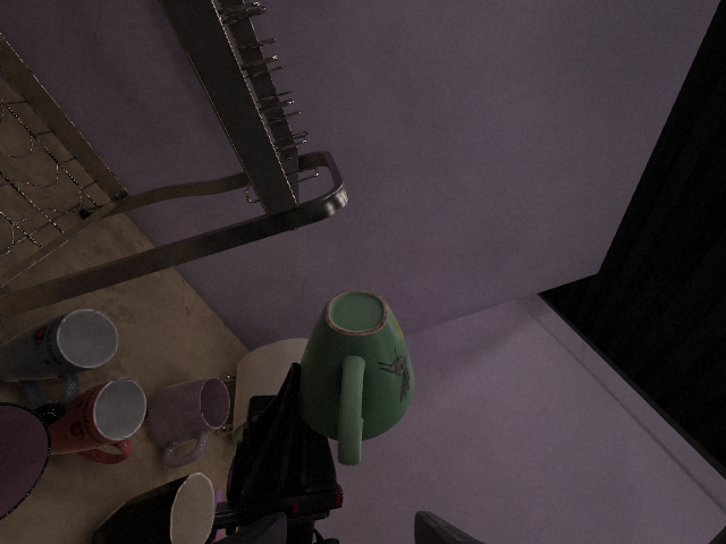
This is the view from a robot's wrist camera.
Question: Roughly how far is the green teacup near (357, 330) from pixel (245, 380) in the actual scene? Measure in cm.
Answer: 60.1 centimetres.

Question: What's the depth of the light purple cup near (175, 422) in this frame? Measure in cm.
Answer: 44.6 centimetres.

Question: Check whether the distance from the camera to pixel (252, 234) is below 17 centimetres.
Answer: Nope.

